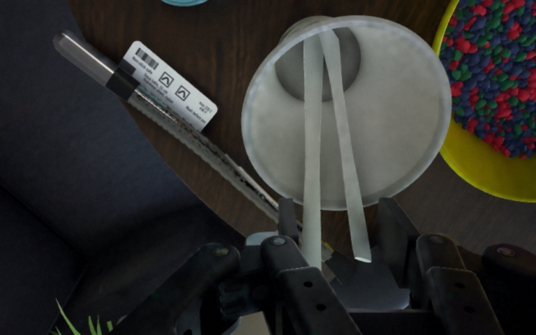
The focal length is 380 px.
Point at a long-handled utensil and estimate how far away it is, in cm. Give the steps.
Pixel: (149, 73)
Endpoints: (166, 129), (197, 89)
Apparent size = √((197 - 166)² + (129 - 89)²) = 51 px
True size ≈ 3.5 cm
Depth = focal length × true size / apparent size = 380 × 3.5 / 51 = 26.1 cm
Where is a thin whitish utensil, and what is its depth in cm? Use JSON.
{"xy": [349, 164], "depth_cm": 18.5}
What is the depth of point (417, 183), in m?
0.31
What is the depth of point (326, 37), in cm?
23.2
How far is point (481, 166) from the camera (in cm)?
24.2
